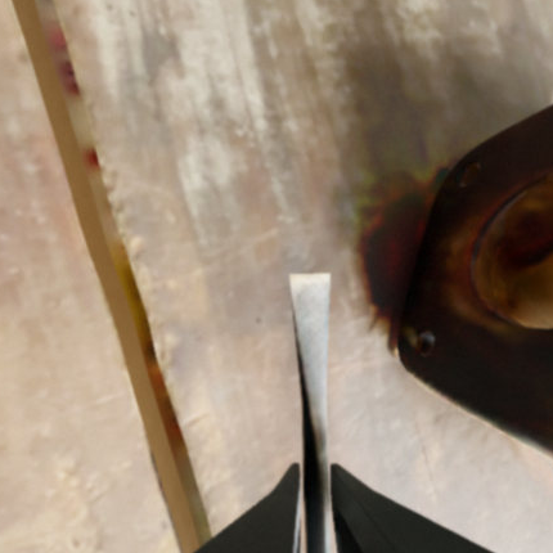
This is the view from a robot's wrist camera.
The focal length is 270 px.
Operator: Is the flat file at <315, 355> more than 21 centimetres from where the picture was taken? Write 1 for yes and 0 for no.
Robot: 0
Operator: More than 20 centimetres between the camera and the spot at pixel <545, 174>? Write 1 for yes and 0 for no.
Robot: 0
Operator: I'd like to know the distance between the flat file at <315, 355> and the spot at pixel <545, 174>. No need to be exact. Write numbers in words.
Robot: Eleven centimetres.
